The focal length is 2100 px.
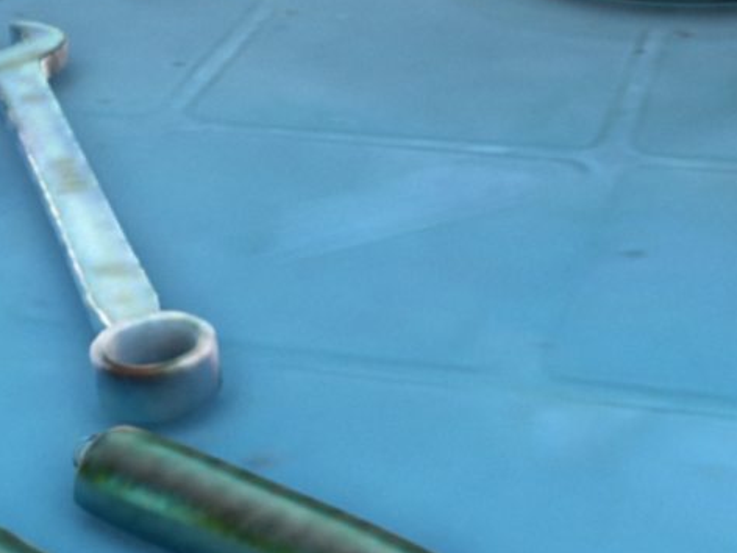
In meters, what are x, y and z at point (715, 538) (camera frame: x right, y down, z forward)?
(0.048, 0.036, 0.300)

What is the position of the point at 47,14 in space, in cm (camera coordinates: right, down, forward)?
(-7.8, -6.4, 50.9)

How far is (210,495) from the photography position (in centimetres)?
29.1

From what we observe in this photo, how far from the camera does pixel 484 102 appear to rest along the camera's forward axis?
1.474 ft

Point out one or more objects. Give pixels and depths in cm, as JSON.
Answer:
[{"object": "combination wrench", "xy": [128, 352], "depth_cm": 34.1}]

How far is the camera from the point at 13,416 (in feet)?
1.095

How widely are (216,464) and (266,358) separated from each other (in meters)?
0.054

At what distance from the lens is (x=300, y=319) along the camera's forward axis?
0.362m

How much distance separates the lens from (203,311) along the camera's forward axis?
365 mm

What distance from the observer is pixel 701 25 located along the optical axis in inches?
19.23

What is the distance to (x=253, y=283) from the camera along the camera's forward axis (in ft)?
1.228

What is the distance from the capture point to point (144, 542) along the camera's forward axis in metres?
0.301
